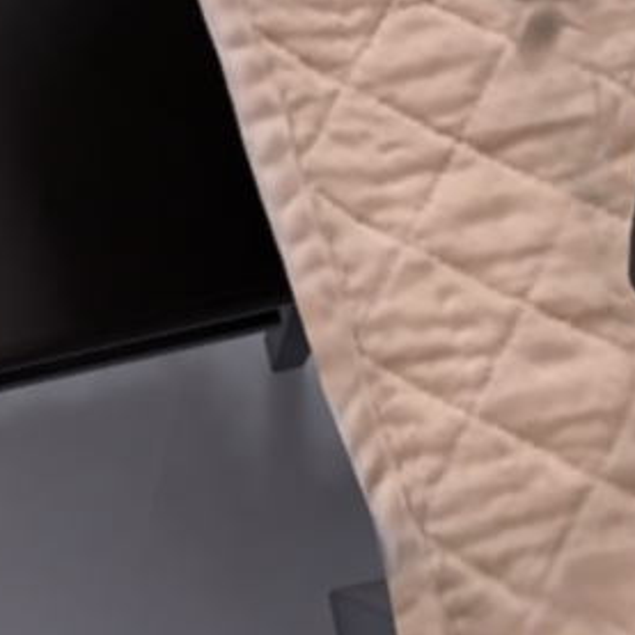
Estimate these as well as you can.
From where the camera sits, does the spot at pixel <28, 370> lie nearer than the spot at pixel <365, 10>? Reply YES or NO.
NO
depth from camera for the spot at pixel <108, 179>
61cm
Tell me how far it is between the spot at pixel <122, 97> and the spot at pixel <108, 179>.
5cm
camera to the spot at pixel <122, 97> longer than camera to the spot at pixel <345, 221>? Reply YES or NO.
YES
